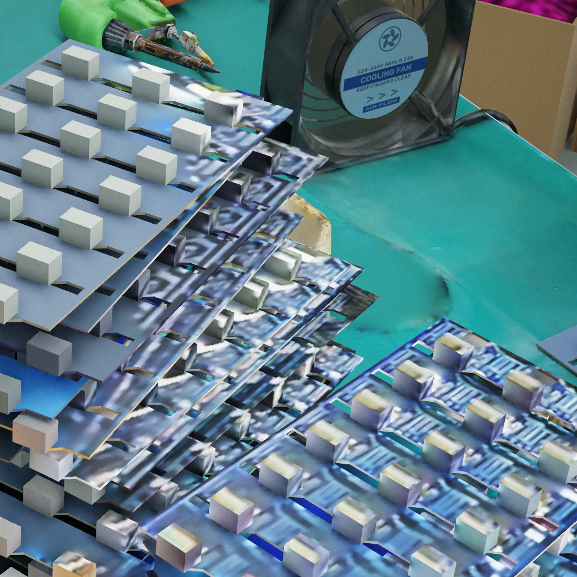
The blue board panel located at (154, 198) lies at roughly 59.0 cm from the camera.
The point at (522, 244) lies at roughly 96.9 cm from the camera.
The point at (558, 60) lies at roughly 240.6 cm from the camera.
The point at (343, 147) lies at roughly 103.0 cm from the camera.
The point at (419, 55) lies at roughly 101.4 cm from the camera.
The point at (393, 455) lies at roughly 58.7 cm from the camera.
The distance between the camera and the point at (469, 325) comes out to 90.0 cm.
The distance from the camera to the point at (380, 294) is 91.6 cm.
